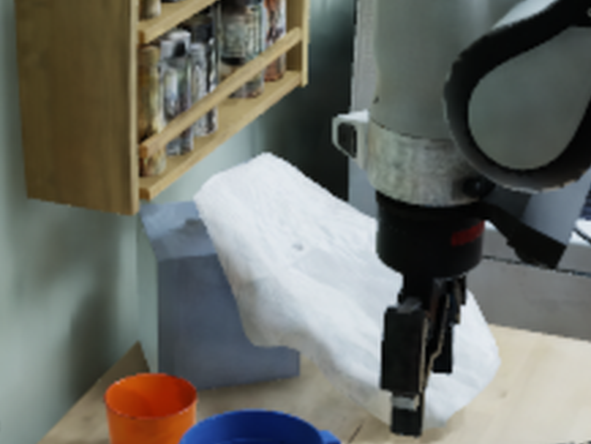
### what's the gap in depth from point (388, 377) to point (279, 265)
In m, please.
Close to 0.31 meters.

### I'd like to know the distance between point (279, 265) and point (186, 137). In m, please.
It's about 0.13 meters.

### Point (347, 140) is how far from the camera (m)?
About 1.18 meters from the camera.

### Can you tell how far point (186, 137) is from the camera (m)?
About 1.43 meters.

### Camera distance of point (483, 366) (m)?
Point (483, 366) sits about 1.44 meters away.

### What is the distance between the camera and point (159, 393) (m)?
I'd say 1.42 meters.

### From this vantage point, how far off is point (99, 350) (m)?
Point (99, 350) sits about 1.56 meters away.

